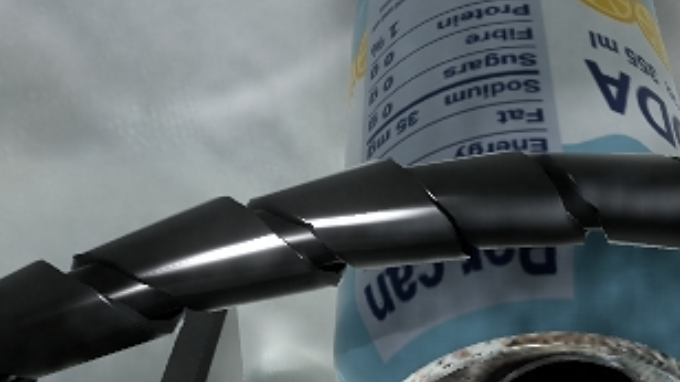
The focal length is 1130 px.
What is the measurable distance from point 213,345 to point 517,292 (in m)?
0.046

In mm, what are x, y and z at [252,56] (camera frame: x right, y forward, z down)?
(-20, 270, -31)

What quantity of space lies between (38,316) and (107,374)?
102mm

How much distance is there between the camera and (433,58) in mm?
196

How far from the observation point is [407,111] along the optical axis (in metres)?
0.190

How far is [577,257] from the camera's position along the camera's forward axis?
0.156 meters

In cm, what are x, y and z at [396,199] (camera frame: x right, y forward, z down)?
(0.6, 11.9, 0.1)

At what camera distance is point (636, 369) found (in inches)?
6.25

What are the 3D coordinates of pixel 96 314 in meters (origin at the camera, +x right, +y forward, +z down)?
(-0.024, 0.113, 0.012)

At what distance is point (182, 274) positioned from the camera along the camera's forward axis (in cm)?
11.5

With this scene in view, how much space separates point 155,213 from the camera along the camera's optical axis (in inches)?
9.62

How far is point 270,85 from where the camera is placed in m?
0.274

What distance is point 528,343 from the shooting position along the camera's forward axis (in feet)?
0.492

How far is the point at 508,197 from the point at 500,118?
0.190 feet

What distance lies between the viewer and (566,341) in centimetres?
14.9
